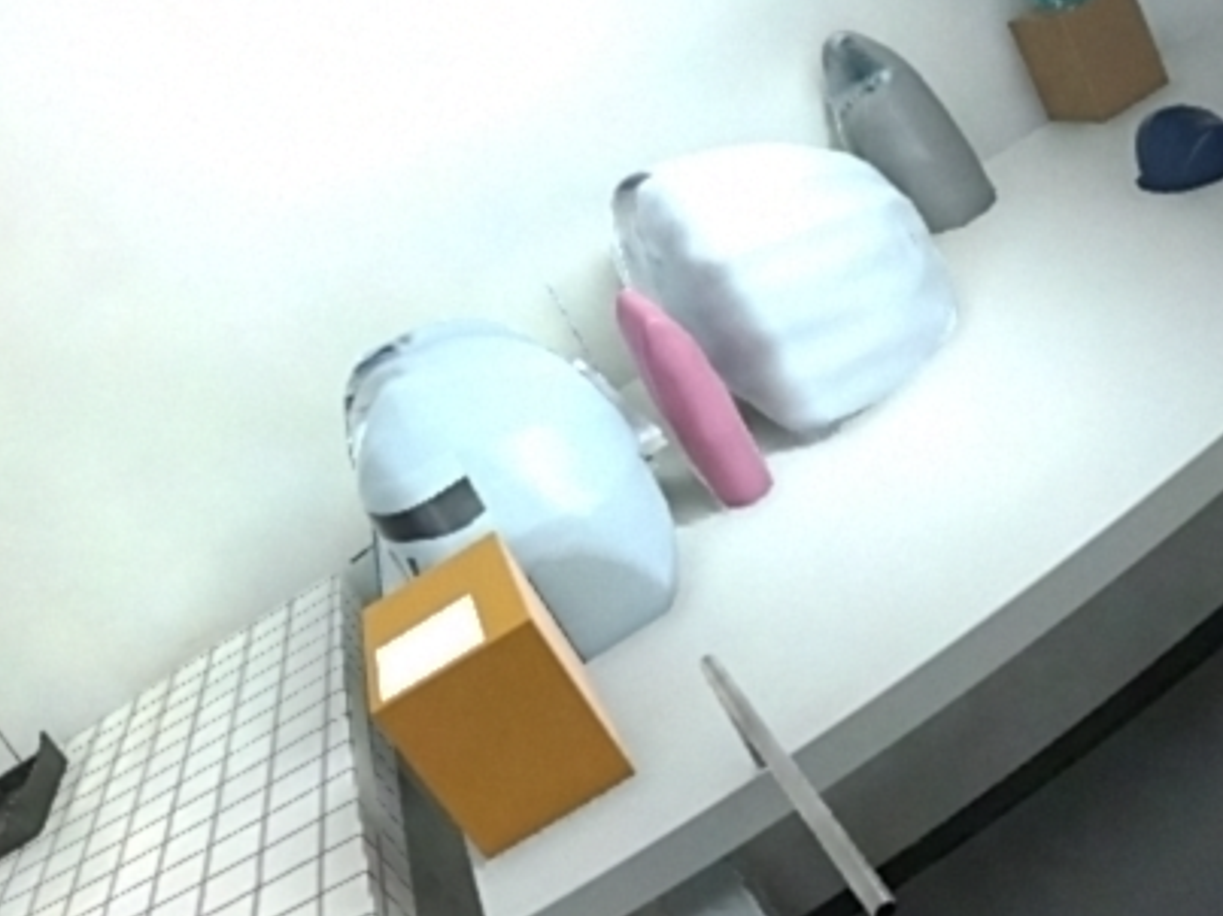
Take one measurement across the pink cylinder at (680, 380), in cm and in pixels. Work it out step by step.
Physical span ≈ 16.6 cm
Edge pixels: (628, 288), (751, 506)
Span in pixels = √((751 - 628)² + (506 - 288)²) = 250 px
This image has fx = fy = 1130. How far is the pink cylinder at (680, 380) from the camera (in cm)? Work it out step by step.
Distance = focal length × physical span / span in pixels = 1130 × 16.6 / 250 = 75.0 cm
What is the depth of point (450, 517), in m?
0.650
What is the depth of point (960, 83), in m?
1.074
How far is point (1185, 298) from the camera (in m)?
0.648
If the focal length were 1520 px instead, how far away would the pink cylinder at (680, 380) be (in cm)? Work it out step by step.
Distance = focal length × physical span / span in pixels = 1520 × 16.6 / 250 = 100.9 cm
